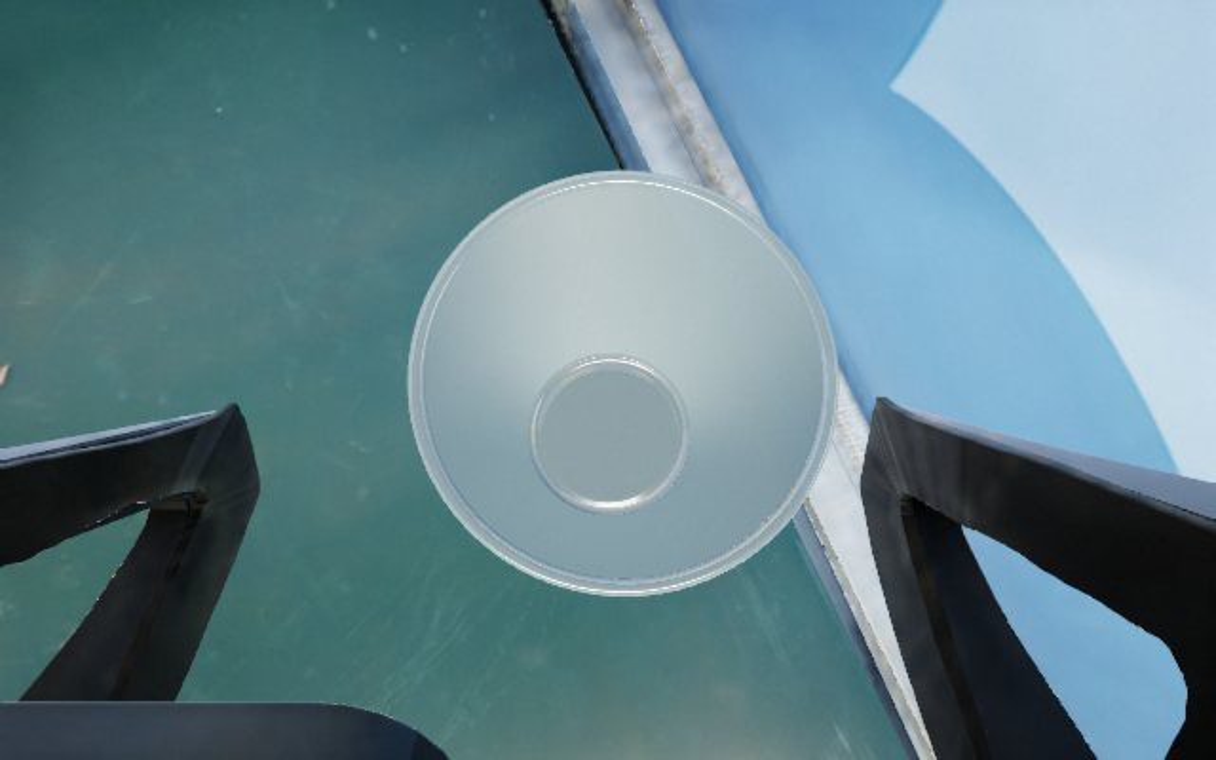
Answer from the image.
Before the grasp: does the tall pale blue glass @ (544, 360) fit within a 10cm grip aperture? Yes.
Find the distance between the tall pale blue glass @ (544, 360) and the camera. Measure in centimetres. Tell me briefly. Close to 24.2cm.
